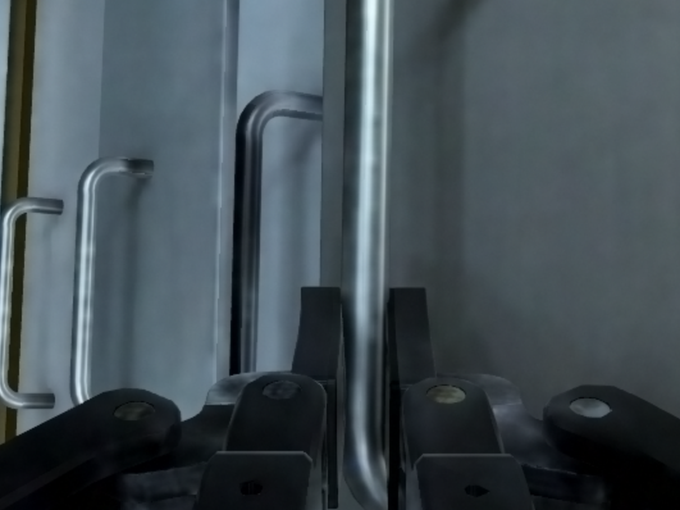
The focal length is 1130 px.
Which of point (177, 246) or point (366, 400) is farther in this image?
point (177, 246)

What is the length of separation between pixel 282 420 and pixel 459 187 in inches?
3.44

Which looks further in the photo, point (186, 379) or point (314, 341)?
point (186, 379)

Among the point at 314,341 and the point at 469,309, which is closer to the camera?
the point at 314,341

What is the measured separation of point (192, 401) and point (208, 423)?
273mm

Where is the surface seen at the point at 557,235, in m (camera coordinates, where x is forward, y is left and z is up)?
(0.193, -0.037, 0.003)

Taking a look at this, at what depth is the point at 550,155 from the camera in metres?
0.195

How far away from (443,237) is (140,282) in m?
0.277

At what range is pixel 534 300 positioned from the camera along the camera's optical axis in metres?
0.197

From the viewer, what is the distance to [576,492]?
0.142 metres

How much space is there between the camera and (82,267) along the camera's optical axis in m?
0.454

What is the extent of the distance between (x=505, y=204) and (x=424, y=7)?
51 millimetres

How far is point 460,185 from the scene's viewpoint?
0.217 m

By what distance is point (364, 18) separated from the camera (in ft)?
0.616

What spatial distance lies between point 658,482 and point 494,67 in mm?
100

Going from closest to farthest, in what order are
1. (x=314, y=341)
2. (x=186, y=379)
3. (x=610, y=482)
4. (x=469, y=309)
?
(x=610, y=482), (x=314, y=341), (x=469, y=309), (x=186, y=379)

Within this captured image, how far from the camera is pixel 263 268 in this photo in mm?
387

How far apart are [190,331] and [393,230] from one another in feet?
0.679

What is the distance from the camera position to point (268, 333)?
1.248 ft

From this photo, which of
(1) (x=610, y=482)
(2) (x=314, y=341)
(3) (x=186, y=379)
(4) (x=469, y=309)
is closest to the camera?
(1) (x=610, y=482)

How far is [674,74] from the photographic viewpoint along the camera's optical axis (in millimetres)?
172

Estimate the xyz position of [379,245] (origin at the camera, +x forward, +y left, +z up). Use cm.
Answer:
(18.5, -0.7, 0.2)

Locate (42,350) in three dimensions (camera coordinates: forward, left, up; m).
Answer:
(0.613, 0.160, -0.051)
